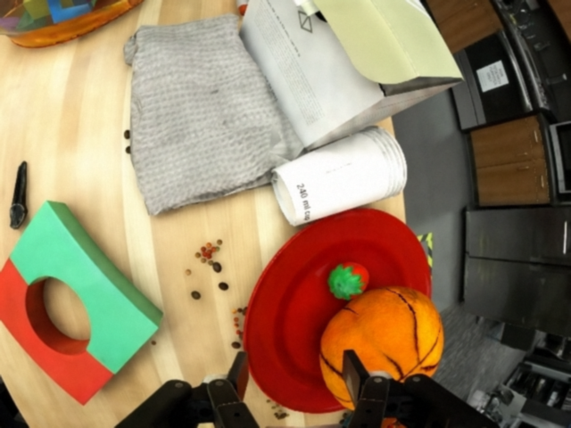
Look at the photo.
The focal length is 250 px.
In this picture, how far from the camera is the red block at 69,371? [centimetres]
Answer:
14.4 centimetres
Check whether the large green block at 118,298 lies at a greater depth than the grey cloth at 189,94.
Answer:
nope
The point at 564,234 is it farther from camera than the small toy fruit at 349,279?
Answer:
yep
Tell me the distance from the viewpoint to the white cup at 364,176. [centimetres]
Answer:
21.1 centimetres
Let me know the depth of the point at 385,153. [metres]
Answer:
0.214 metres
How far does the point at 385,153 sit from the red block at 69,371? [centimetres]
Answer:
37.0 centimetres
